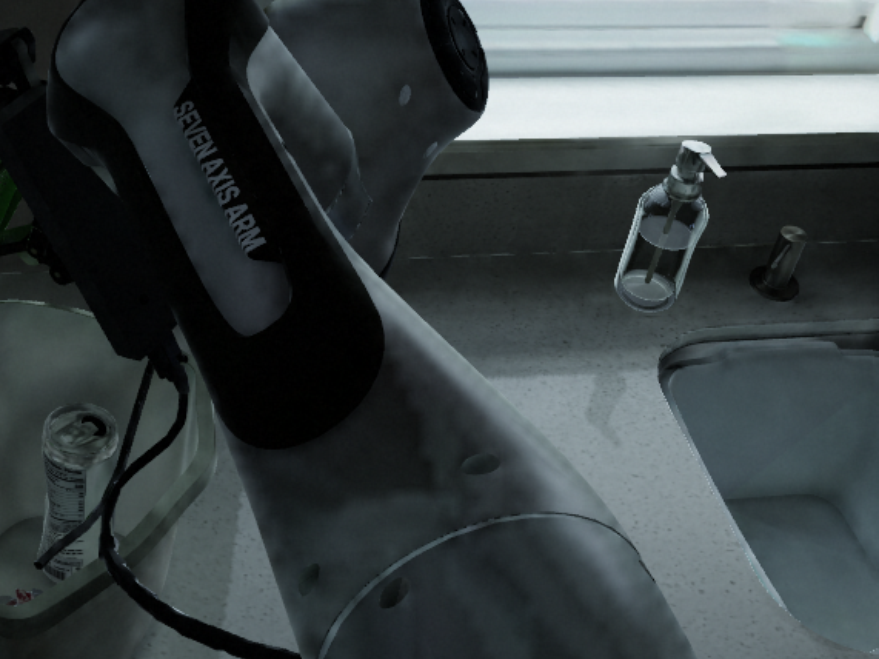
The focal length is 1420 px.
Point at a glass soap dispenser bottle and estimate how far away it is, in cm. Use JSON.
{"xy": [651, 253], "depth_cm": 143.2}
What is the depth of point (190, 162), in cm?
50.4
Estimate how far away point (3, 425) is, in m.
1.110
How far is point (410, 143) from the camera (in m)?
0.627
